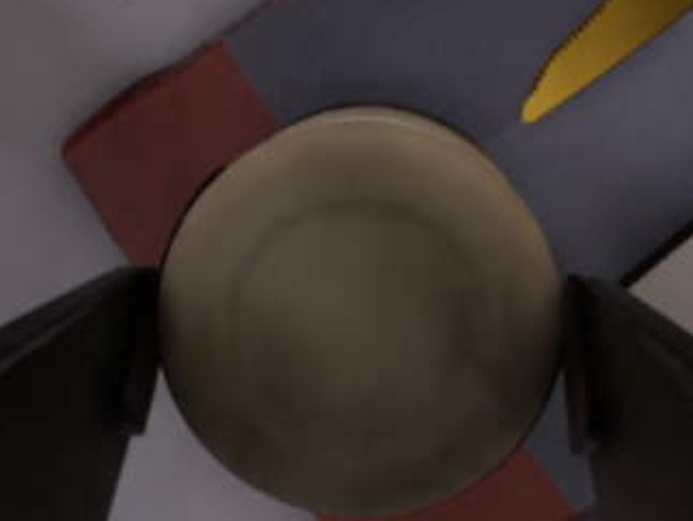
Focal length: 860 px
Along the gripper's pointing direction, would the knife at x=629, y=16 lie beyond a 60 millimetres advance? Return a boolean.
true

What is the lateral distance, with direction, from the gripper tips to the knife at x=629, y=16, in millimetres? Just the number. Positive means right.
+63

